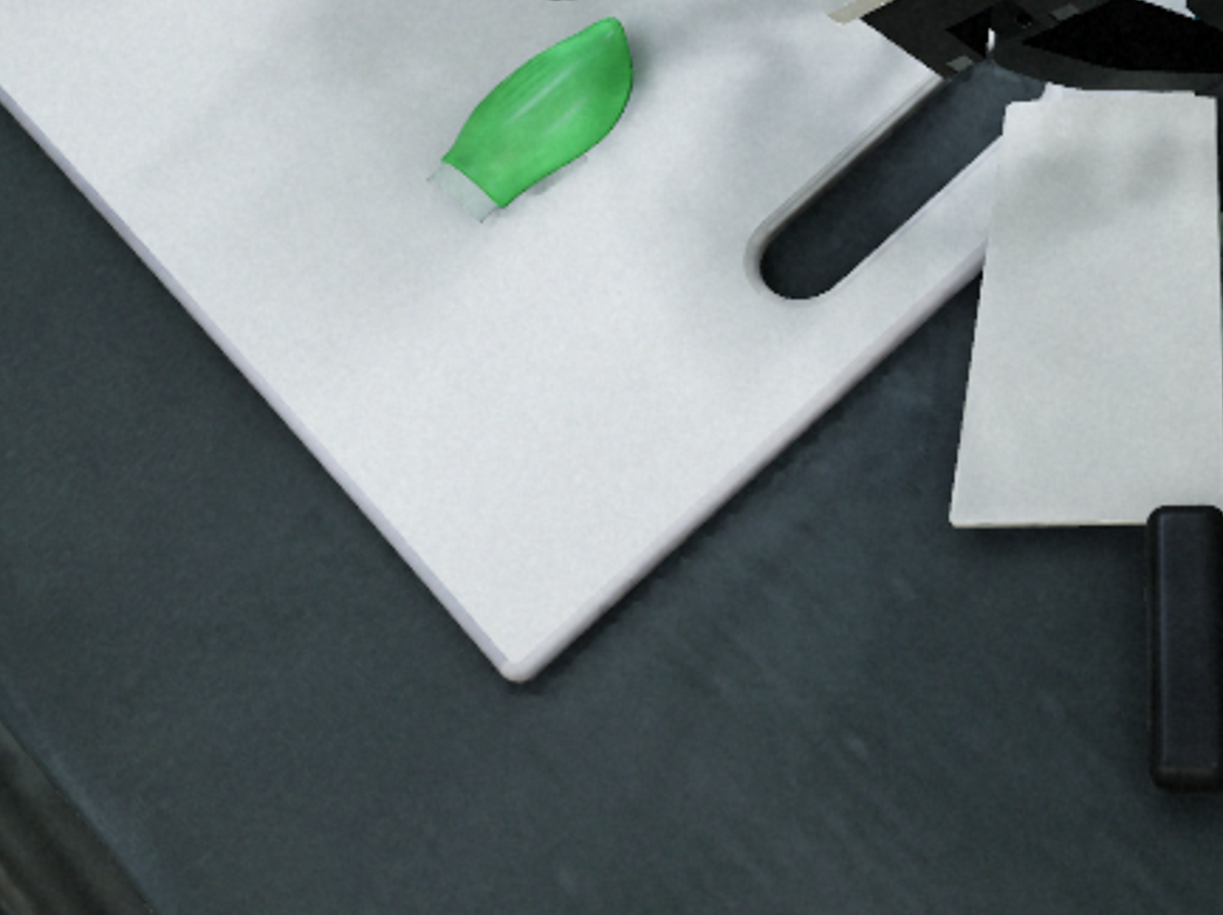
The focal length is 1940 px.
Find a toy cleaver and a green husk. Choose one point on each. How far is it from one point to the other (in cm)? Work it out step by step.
Toy cleaver: at (1083, 179), depth ≈ 42.7 cm
Green husk: at (571, 105), depth ≈ 45.9 cm
Gap in the image plane ≈ 11.9 cm
Depth gap = 45.9 − 42.7 = 3.2 cm
Distance = √(gap in the image plane² + depth gap²) = √(11.9² + 3.2²) = 12.3 cm
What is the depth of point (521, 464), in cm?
42.3
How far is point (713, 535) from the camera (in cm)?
41.1
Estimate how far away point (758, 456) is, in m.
0.412
